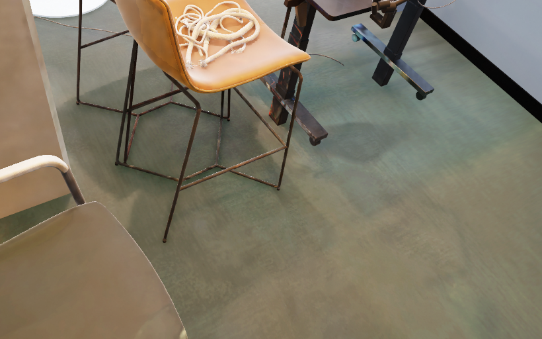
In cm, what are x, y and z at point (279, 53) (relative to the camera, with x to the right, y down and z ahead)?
(2.5, -34.8, 135.5)

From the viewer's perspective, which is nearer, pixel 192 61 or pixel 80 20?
pixel 192 61

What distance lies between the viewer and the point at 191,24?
1347 millimetres

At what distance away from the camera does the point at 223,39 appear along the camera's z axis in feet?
4.446

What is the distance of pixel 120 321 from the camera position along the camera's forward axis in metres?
1.053

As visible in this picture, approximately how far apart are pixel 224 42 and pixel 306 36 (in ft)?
1.752

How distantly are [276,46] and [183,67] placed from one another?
0.397 m

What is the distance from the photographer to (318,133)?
6.421ft

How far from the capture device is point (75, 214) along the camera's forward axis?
119.3cm

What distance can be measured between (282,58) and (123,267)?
725mm

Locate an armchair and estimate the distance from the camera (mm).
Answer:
(26, 283), 1071 mm

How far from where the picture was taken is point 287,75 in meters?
1.964

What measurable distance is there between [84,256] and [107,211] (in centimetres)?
14.6

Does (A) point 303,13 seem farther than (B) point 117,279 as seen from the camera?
Yes

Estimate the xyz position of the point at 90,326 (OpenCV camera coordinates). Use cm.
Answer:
(-41.2, 35.6, 103.7)

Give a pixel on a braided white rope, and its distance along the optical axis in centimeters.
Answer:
(203, 64), 127.6 centimeters

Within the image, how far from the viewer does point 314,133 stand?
76.91 inches

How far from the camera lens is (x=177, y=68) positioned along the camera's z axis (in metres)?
1.103

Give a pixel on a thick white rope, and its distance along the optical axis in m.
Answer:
(236, 35), 1.375 m

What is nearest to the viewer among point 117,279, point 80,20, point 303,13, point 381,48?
point 117,279
